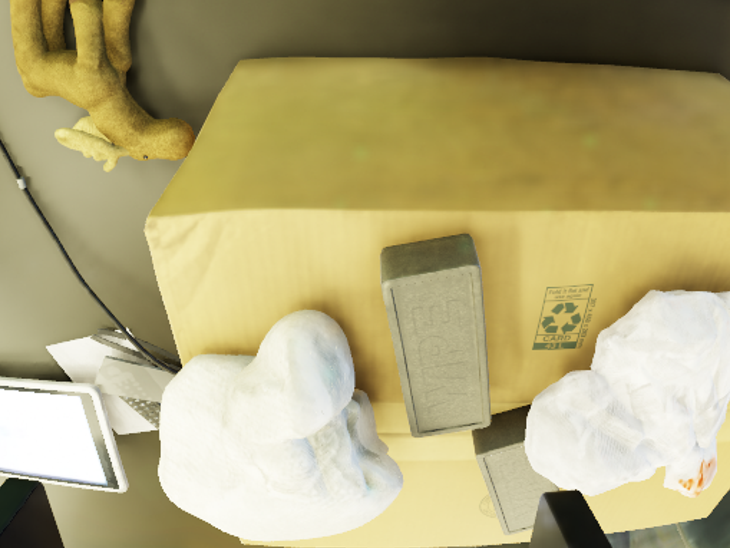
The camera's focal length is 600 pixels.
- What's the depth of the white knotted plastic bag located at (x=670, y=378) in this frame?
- Approx. 30.2 centimetres.
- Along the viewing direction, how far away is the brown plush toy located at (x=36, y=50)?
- Approx. 44.9 centimetres.
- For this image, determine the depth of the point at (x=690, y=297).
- Approx. 30.4 centimetres.
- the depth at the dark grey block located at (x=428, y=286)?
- Approx. 29.4 centimetres.
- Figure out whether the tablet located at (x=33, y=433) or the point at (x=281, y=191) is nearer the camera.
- The point at (x=281, y=191).
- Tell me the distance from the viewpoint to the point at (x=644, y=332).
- Approx. 29.8 centimetres.
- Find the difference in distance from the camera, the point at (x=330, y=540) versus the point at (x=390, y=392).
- Approx. 12.4 centimetres.
